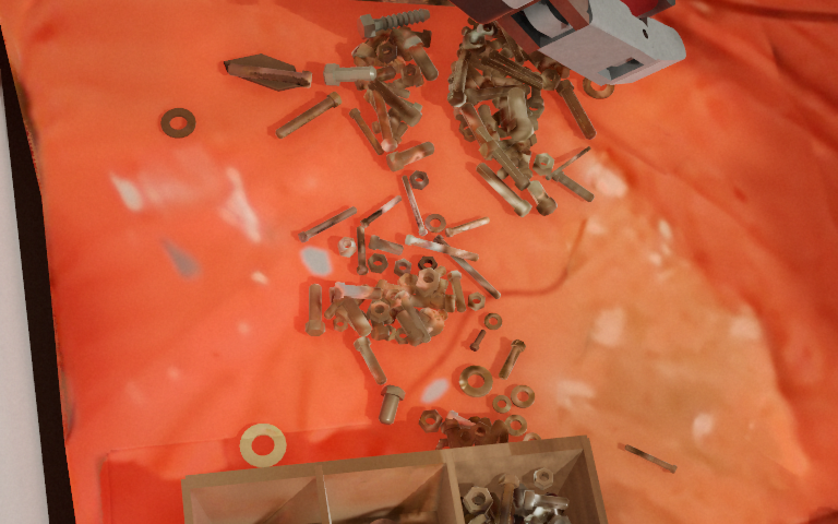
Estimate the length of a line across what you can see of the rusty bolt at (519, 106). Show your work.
Actual size: about 3.1 cm
Endpoints: (519, 88), (519, 140)
Apparent size = 140 - 88 = 52 px
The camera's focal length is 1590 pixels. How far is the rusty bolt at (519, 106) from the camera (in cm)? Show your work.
Depth = focal length * actual size / apparent size = 1590 * 3.1 / 52 = 94.8 cm
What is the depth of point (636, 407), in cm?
84.4
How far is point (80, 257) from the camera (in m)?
0.865
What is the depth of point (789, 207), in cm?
90.7
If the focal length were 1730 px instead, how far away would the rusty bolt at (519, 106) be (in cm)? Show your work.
Depth = focal length * actual size / apparent size = 1730 * 3.1 / 52 = 103.1 cm
